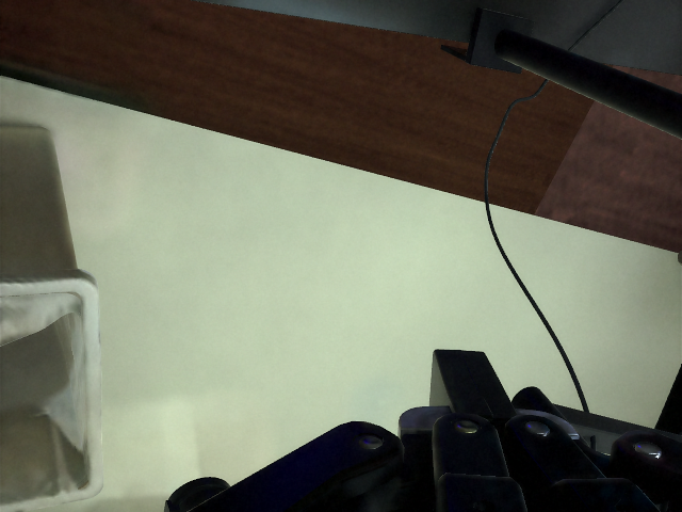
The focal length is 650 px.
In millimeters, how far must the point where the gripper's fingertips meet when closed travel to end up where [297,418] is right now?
1960

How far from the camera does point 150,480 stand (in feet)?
6.39

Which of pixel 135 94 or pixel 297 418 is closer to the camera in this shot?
pixel 135 94

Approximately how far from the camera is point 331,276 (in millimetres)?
1834

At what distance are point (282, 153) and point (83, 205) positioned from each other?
1.554 ft

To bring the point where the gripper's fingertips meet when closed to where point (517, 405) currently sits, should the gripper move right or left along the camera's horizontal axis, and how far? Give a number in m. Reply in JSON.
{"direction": "right", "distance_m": 0.091}

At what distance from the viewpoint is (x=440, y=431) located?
0.12m

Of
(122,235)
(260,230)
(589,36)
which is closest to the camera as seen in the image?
(589,36)

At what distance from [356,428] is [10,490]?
102.4 cm

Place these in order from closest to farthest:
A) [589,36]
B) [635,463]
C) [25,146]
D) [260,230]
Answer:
[635,463], [589,36], [25,146], [260,230]

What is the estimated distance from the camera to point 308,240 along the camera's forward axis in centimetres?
174.3

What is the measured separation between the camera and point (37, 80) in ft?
4.27

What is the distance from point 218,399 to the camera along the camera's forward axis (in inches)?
74.59

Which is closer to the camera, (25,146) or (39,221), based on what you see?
(39,221)

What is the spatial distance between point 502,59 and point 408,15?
126 millimetres

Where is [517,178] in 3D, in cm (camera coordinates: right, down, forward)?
(52.1, -22.8, 192.6)

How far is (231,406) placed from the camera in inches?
75.91

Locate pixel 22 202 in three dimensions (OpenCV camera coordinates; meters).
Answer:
(-0.499, -0.084, 1.022)

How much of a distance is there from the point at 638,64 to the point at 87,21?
101.5cm

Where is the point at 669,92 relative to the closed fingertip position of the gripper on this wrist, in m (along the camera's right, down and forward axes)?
(0.234, -0.165, 0.355)

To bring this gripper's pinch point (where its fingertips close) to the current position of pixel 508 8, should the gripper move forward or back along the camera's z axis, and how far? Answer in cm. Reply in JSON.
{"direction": "forward", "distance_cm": 54.2}

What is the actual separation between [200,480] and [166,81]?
120.3 centimetres

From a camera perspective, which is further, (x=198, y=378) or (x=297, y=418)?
(x=297, y=418)

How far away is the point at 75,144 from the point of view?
4.557ft

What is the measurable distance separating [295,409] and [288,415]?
3.1 cm

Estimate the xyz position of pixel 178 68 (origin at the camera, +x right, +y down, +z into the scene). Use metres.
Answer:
(-0.348, -0.401, 1.397)

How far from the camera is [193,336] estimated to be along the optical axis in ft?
5.74
